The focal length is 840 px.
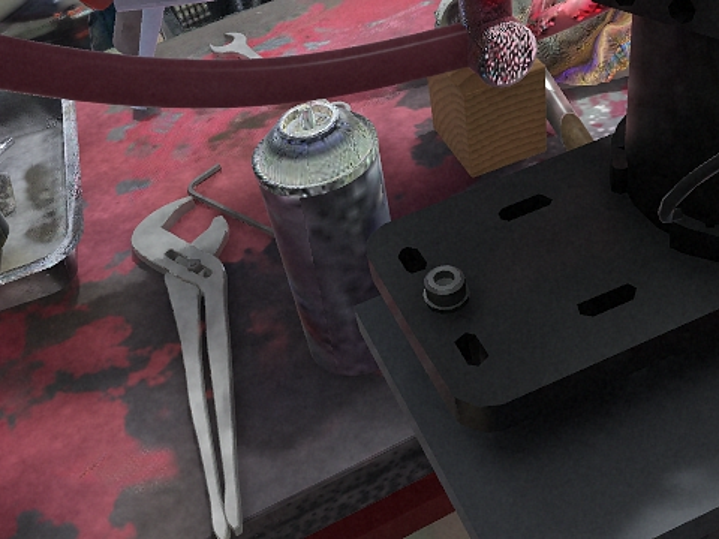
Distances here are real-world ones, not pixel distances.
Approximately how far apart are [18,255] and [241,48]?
29.6 centimetres

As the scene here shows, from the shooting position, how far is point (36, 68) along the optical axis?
46.5 cm

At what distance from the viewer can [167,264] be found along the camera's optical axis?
59.2cm

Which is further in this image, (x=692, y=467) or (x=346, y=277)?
(x=346, y=277)

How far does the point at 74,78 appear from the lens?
47.5cm

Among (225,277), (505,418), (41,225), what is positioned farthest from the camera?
(41,225)

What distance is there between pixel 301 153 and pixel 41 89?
6.83 inches

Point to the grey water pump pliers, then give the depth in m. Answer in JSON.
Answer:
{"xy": [198, 264], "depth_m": 0.582}

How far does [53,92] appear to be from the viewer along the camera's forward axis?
476 mm

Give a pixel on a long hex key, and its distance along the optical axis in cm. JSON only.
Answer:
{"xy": [247, 219], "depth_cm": 62.0}

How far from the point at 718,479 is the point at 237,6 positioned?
1595 mm

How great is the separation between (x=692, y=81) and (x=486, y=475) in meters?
0.104

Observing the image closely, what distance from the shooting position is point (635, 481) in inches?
7.85

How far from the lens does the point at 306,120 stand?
0.406 meters

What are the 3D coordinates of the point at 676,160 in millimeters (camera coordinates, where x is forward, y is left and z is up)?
(195, -74, 25)

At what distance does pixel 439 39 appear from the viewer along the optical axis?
0.548m

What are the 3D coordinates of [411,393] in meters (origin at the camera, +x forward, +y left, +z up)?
(0.230, -0.014, -0.034)

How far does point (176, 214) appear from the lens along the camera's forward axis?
0.637 metres

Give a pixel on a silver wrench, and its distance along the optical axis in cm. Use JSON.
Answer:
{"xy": [237, 47], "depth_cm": 80.7}

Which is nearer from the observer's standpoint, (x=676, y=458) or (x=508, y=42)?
(x=676, y=458)
